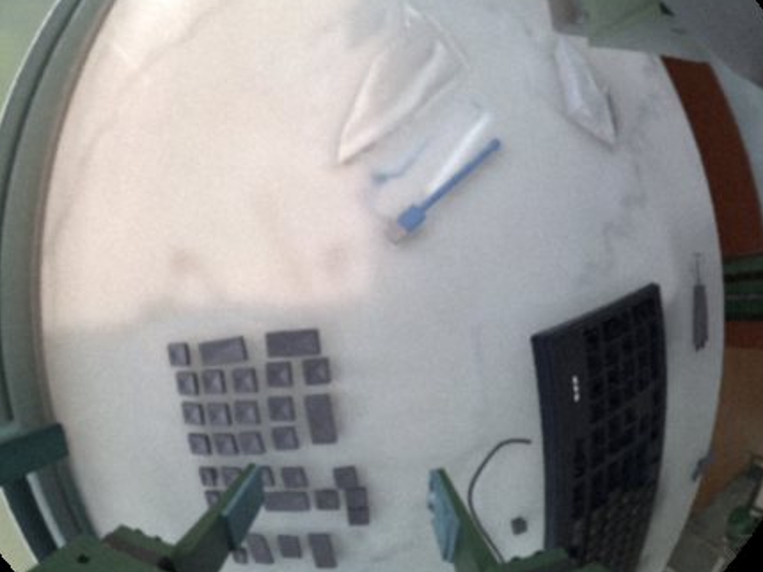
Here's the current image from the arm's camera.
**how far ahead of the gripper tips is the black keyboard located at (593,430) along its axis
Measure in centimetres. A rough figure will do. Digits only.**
4

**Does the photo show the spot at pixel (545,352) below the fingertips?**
No.

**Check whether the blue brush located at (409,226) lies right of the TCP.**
Yes.

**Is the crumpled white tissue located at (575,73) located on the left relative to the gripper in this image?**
No.

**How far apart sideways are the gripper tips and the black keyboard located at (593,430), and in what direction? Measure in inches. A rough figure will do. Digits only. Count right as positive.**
+7

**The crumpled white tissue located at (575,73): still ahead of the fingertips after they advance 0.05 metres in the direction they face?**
No.

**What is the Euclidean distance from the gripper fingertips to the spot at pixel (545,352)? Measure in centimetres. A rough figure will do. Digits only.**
15

